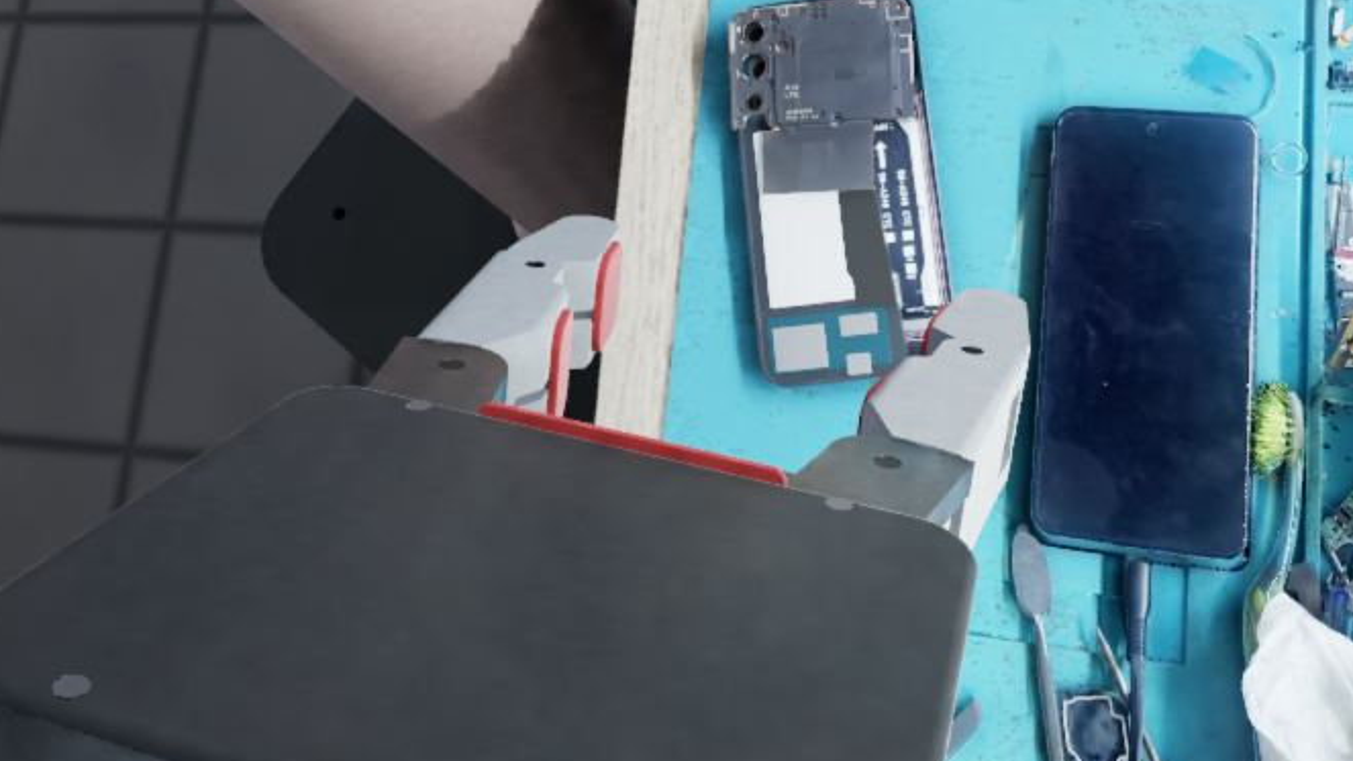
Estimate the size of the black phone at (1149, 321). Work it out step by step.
Physical size ≈ 16.0 cm
Edges: (1137, 548), (1161, 110)
Apparent size = √((1161 − 1137)² + (548 − 110)²) = 439 px
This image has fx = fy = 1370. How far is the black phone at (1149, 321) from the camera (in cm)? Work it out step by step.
Depth = focal length × physical size / apparent size = 1370 × 16.0 / 439 = 49.9 cm
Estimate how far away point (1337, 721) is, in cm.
44.3
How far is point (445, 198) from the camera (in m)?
1.141
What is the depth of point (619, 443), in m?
0.280
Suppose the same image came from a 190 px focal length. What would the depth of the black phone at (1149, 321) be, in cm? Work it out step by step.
Depth = focal length × physical size / apparent size = 190 × 16.0 / 439 = 6.9 cm
